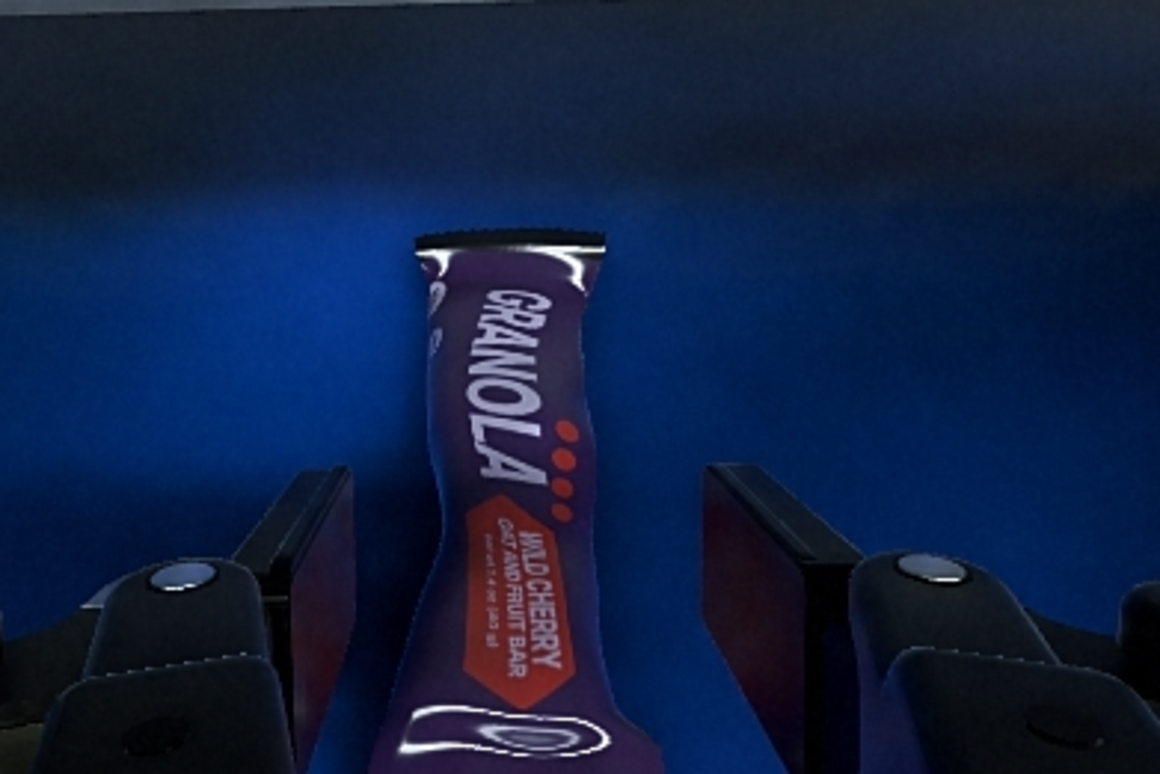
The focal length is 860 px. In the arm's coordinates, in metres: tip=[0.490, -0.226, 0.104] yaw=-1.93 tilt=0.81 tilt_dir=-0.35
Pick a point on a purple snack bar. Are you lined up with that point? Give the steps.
Purple snack bar: pixel (532, 719)
Going straight down, the gripper lands at: (521, 669)
Offset right in the picture: about 0.002 m
Offset up in the picture: about -0.008 m
Picture right, in the arm's axes = (cos(yaw), sin(yaw)) = (cos(-1.93), sin(-1.93)) = (-0.352, -0.936)
Picture up, in the arm's axes = (-sin(yaw), cos(yaw)) = (0.936, -0.352)
Move = offset right * picture right + offset up * picture up = 0.002 * (-0.352, -0.936) + (-0.008) * (0.936, -0.352) = (-0.008, 0.001) m
Target = tip + move = (0.490, -0.226) + (-0.008, 0.001) = (0.482, -0.225) m
Distance to move = sqrt((-0.008)^2 + 0.001^2) = 0.008 m
Lined up (within 0.02 m)? 0.008 < 0.02, so yes
